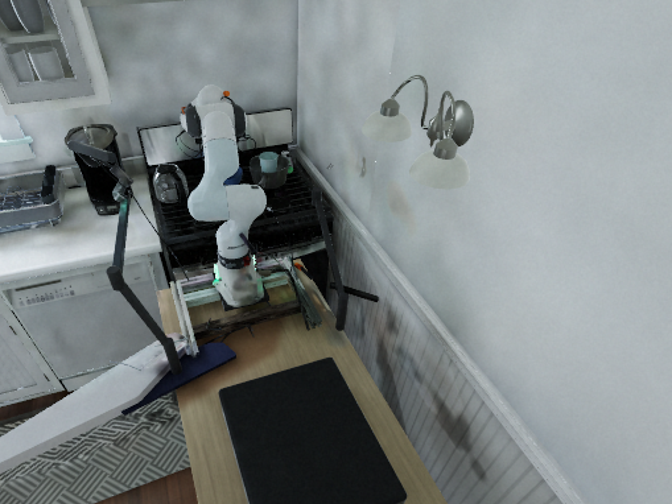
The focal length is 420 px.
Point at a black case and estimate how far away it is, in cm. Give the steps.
Position in the image: (291, 414)
Endpoints: (240, 478), (377, 438)
Apparent span = √((377 − 240)² + (478 − 438)²) = 143 px
Physical span ≈ 36.1 cm
Depth = focal length × physical span / apparent span = 420 × 36.1 / 143 = 106.0 cm
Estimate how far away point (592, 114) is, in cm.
78.0
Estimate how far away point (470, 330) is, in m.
1.273
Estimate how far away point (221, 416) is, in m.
1.257
